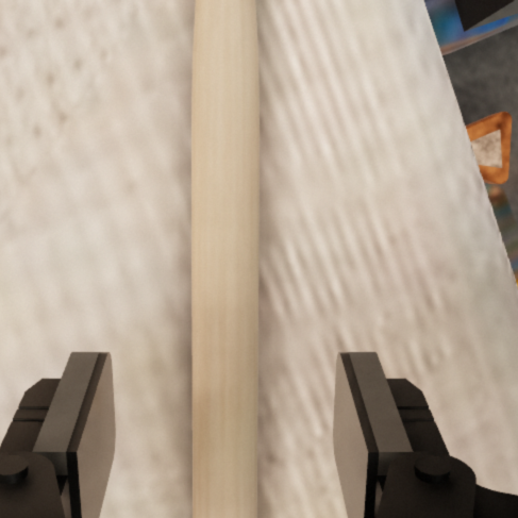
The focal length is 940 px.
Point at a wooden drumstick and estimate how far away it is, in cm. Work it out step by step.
Pixel: (230, 30)
Edge pixels: (191, 306), (258, 306)
Size in pixels = 258 − 191 = 67 px
Actual size ≈ 1.7 cm
Distance = focal length × actual size ÷ size in pixels = 940 × 1.7 ÷ 67 = 23.9 cm
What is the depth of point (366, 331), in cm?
25.0
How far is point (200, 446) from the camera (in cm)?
23.9
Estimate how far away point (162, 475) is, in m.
0.255
